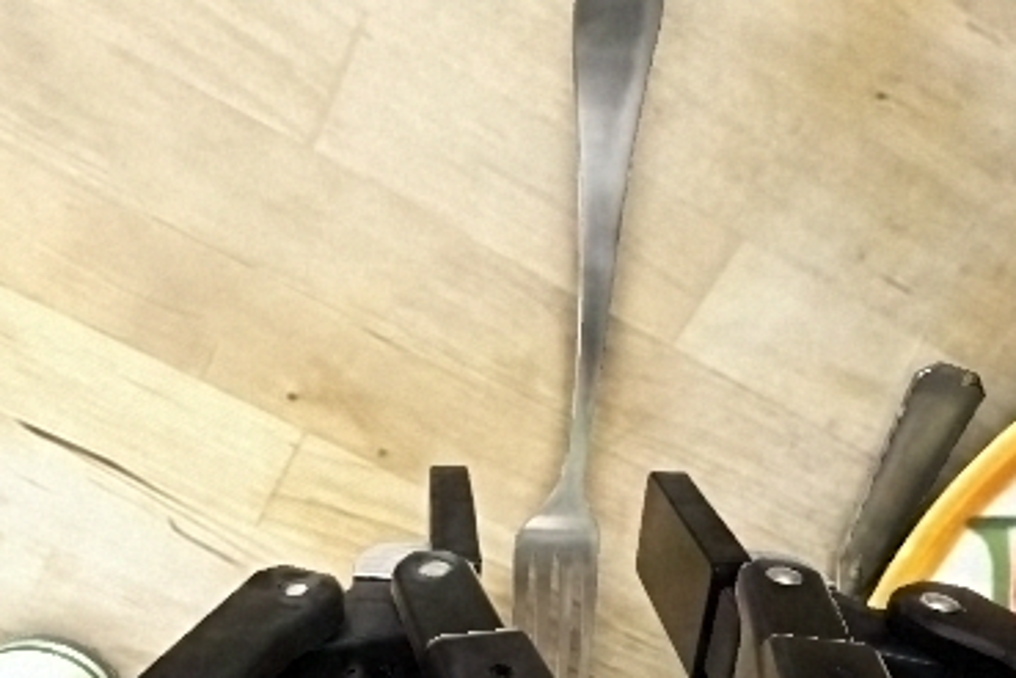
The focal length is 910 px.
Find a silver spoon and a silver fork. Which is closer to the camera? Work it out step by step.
Silver spoon: at (907, 486), depth: about 25.8 cm
Silver fork: at (604, 6), depth: about 21.2 cm
Depths: 21.2 < 25.8
Closer to the camera: silver fork
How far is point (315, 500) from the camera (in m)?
0.263
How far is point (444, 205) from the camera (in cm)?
23.1
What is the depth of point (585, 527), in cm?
26.3
